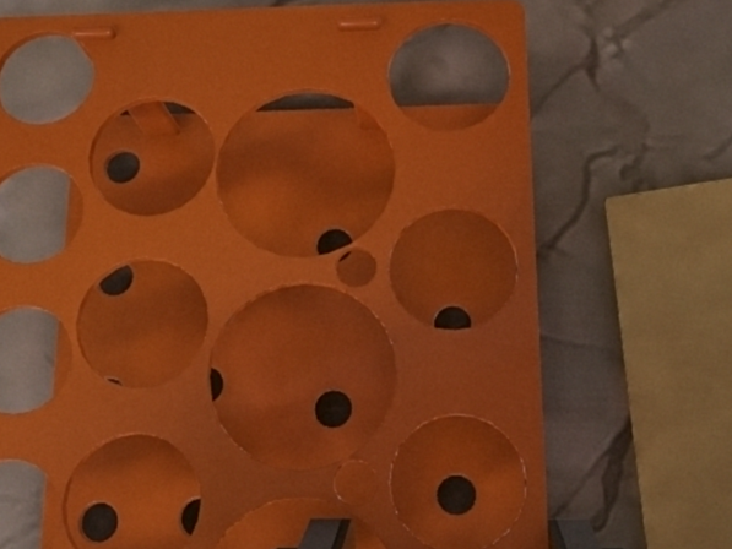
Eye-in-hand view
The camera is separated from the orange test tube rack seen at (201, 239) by 162 millimeters.
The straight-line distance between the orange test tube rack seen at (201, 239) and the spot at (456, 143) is 47 millimeters.
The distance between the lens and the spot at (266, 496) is 149 millimeters.
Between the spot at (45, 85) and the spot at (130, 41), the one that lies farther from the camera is the spot at (45, 85).
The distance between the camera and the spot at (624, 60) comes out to 225 millimeters.
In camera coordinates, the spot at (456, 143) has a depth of 162 millimeters.
